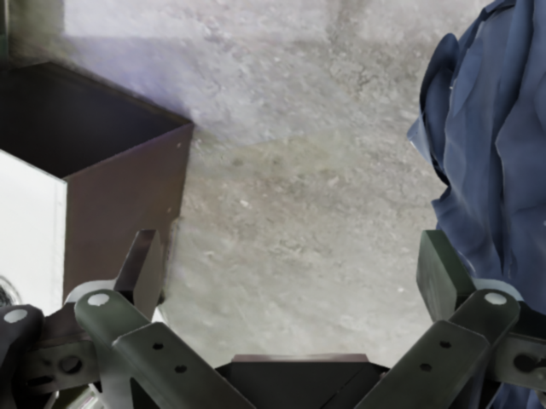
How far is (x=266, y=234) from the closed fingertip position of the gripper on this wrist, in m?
1.25

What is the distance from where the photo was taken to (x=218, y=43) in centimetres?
128.5

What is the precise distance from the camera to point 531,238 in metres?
0.20

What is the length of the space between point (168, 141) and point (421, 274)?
1.20m

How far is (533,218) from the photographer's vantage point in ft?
0.65

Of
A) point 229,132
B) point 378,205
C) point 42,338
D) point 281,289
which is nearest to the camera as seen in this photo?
point 42,338

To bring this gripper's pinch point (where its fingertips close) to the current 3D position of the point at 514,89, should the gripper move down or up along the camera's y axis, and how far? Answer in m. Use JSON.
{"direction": "up", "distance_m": 0.056}

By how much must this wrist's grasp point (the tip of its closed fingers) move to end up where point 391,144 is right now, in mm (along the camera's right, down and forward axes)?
(252, -143, 999)

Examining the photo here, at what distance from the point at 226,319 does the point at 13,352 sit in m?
1.54

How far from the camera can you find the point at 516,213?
0.684 feet

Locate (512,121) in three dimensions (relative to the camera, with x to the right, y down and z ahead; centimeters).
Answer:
(8.8, -3.0, 20.0)

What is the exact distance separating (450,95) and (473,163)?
0.167 ft

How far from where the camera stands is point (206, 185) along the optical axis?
1.46m

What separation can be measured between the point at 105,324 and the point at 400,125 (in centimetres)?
110.5

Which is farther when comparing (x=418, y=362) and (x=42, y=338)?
(x=42, y=338)

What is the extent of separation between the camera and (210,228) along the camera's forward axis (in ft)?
4.97

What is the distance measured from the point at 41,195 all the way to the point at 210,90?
48.5 cm

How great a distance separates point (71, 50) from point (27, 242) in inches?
24.04

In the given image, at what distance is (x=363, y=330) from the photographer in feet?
4.65

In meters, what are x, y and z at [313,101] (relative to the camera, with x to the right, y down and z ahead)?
(0.092, -0.232, 1.236)

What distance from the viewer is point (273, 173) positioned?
1.36 metres

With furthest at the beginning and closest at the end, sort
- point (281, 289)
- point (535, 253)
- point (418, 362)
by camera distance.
1. point (281, 289)
2. point (535, 253)
3. point (418, 362)

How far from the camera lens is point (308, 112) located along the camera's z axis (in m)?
1.25

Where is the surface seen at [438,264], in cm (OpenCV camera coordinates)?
(4.9, 1.8, 16.2)

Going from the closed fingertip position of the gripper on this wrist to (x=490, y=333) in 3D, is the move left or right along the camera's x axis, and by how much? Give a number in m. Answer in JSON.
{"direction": "right", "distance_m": 0.043}

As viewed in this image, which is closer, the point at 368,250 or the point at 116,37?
the point at 368,250

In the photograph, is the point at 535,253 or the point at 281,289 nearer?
the point at 535,253
